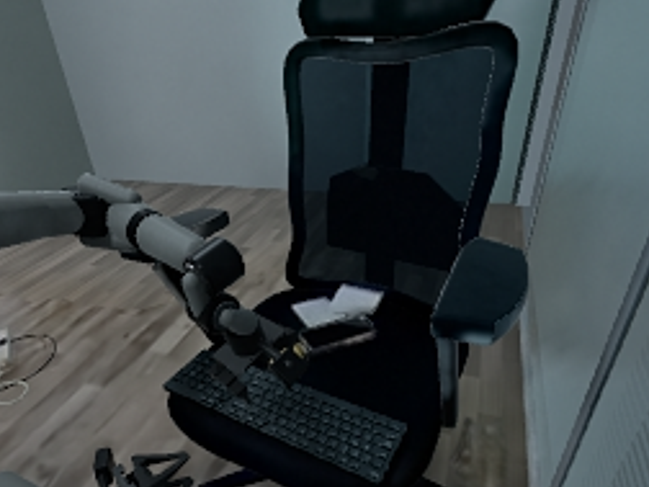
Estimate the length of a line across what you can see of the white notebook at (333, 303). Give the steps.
Physical span: about 21.4 cm
Edge pixels: (294, 312), (383, 293)
Span in pixels = sqrt((383 - 294)^2 + (312 - 293)^2) = 91 px
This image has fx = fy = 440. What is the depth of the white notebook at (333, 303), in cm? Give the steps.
Depth = focal length * physical span / span in pixels = 440 * 21.4 / 91 = 103.5 cm
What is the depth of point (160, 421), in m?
1.412
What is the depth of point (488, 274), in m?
0.575
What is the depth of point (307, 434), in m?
0.727
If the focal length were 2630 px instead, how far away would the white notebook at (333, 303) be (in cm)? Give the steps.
Depth = focal length * physical span / span in pixels = 2630 * 21.4 / 91 = 618.5 cm
